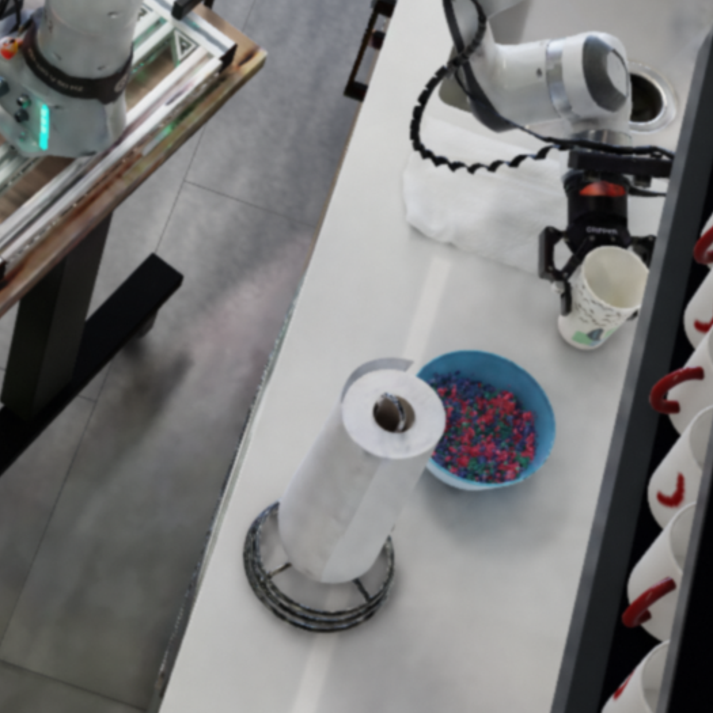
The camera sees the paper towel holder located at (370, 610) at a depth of 2.36 m.
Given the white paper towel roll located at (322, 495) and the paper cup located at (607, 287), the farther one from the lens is the paper cup.
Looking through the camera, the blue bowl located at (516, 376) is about 2.52 m away.
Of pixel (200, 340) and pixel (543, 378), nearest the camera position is pixel (543, 378).
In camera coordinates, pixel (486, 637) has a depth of 2.40 m.
